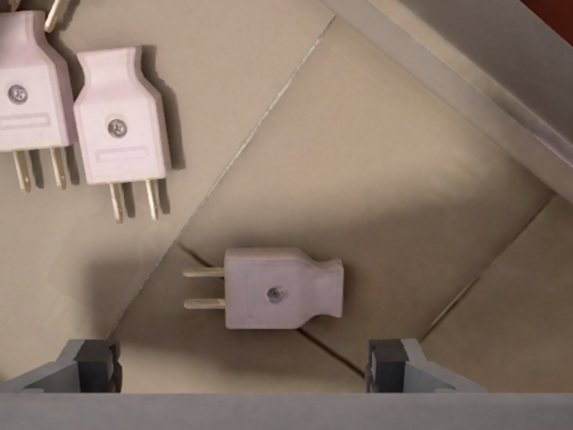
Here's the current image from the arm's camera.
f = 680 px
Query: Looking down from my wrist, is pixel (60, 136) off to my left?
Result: yes
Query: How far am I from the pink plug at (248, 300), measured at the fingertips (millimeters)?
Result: Approximately 38mm.
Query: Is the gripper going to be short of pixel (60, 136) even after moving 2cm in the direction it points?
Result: yes
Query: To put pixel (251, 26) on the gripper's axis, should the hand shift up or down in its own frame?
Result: Up.
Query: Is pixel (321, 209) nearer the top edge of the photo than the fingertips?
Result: Yes.
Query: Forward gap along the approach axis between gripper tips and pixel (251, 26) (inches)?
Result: Roughly 2.0in.
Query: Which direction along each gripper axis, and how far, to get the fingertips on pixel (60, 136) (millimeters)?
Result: 61mm to the left; 63mm up; 35mm forward.
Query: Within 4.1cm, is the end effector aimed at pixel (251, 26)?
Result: no
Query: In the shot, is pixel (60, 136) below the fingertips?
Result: No.
